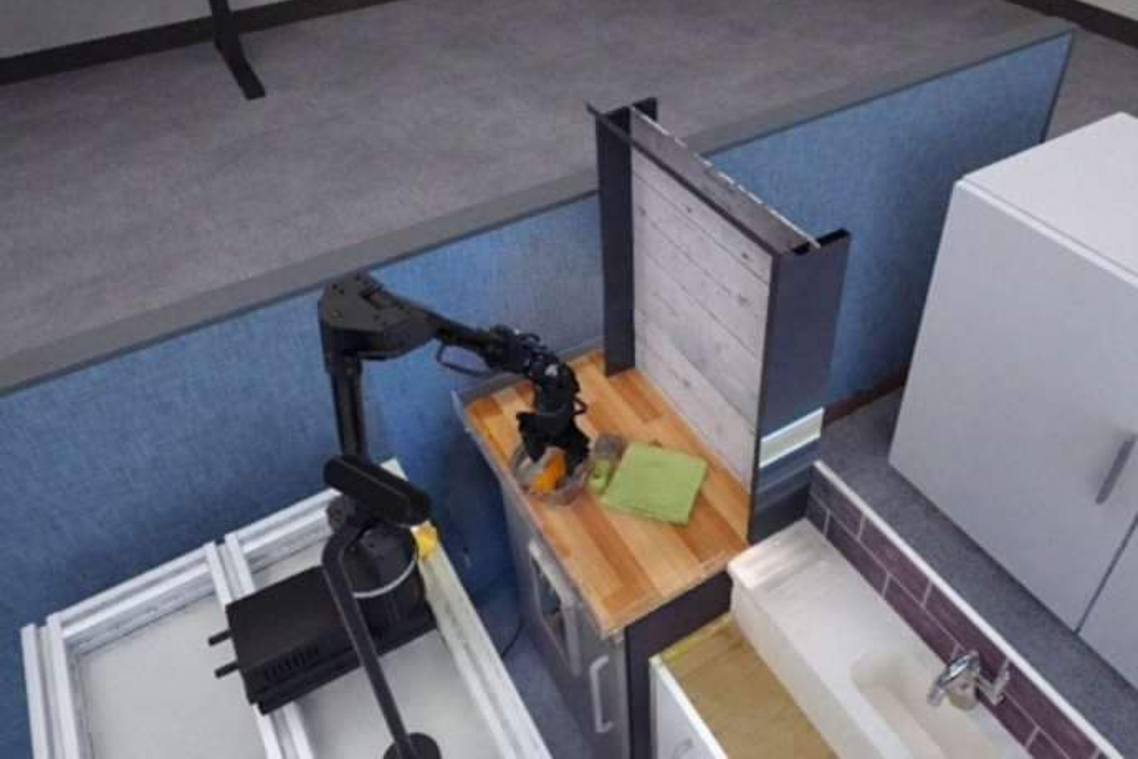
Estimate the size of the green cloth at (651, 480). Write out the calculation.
Real size ≈ 10.8 cm
Endpoints: (615, 470), (696, 493)
Size in pixels = √((696 − 615)² + (493 − 470)²) = 84 px
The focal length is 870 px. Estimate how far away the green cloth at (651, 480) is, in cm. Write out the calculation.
Distance = focal length × real size ÷ size in pixels = 870 × 10.8 ÷ 84 = 111.9 cm
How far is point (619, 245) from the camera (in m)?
1.134
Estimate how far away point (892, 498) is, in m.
1.779
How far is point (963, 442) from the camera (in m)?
1.574
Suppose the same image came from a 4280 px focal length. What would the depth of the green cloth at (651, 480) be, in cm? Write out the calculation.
Distance = focal length × real size ÷ size in pixels = 4280 × 10.8 ÷ 84 = 550.3 cm
